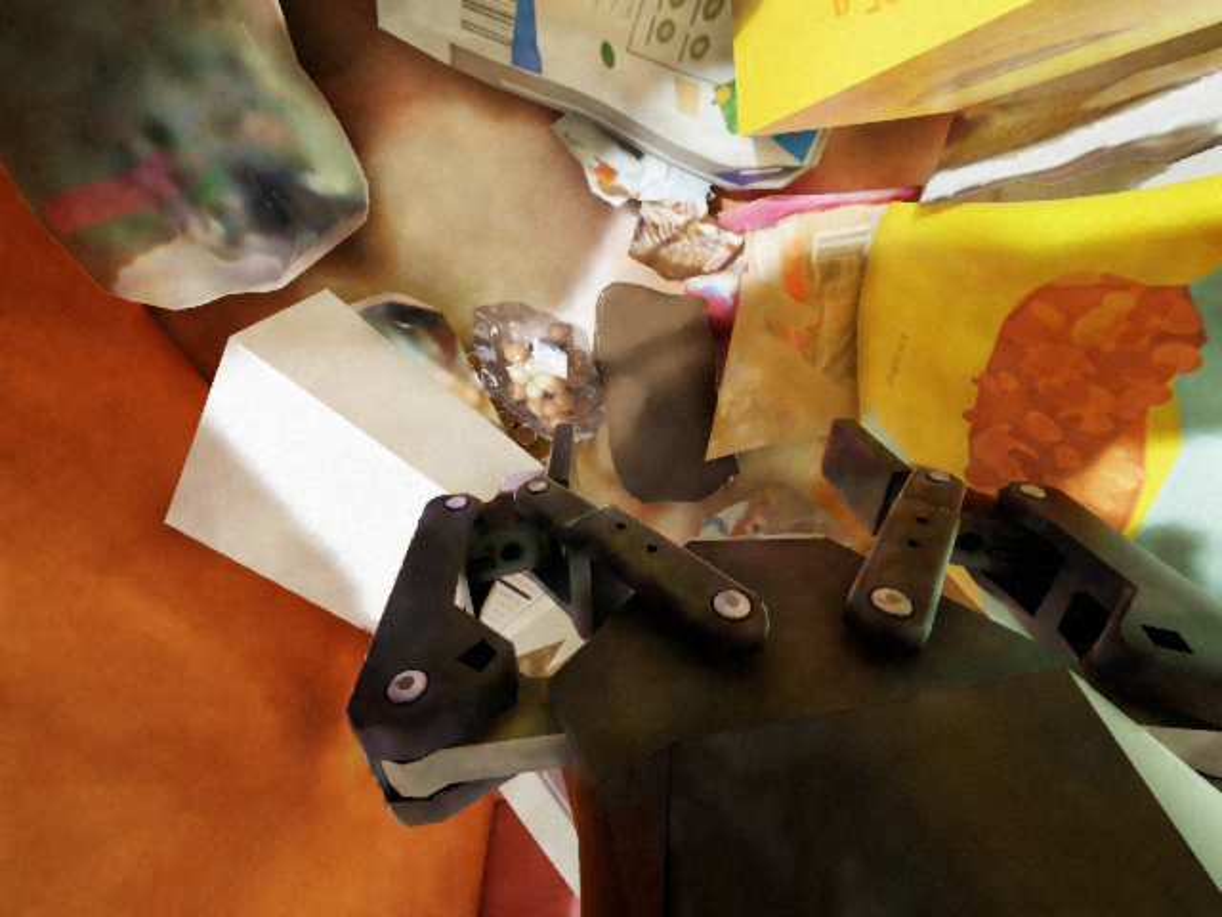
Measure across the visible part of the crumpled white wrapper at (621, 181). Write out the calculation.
Real size: about 2.3 cm
Edge pixels: (611, 202), (639, 149)
Size in the image = sqrt((639 - 611)^2 + (202 - 149)^2) = 60 px
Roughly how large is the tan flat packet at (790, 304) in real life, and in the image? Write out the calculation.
Real size: about 10.3 cm
Edge pixels: (782, 442), (796, 219)
Size in the image = sqrt((796 - 782)^2 + (442 - 219)^2) = 223 px
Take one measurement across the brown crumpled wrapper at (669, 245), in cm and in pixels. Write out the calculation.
Real size: about 3.4 cm
Edge pixels: (648, 267), (708, 207)
Size in the image = sqrt((708 - 648)^2 + (267 - 207)^2) = 85 px
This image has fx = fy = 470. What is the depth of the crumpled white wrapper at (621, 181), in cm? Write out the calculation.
Distance from the camera = focal length * real size / size in the image = 470 * 2.3 / 60 = 18.0 cm
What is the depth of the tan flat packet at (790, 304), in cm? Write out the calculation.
Distance from the camera = focal length * real size / size in the image = 470 * 10.3 / 223 = 21.7 cm
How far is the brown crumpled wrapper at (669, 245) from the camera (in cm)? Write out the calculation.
Distance from the camera = focal length * real size / size in the image = 470 * 3.4 / 85 = 18.8 cm
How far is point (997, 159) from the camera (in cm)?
15.2
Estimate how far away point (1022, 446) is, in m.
0.140
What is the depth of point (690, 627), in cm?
7.4
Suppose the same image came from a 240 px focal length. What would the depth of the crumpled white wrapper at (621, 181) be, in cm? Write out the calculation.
Distance from the camera = focal length * real size / size in the image = 240 * 2.3 / 60 = 9.2 cm
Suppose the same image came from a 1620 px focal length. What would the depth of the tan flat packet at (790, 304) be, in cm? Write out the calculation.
Distance from the camera = focal length * real size / size in the image = 1620 * 10.3 / 223 = 74.8 cm
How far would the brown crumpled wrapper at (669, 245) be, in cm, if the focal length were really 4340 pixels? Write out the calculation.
Distance from the camera = focal length * real size / size in the image = 4340 * 3.4 / 85 = 173.6 cm
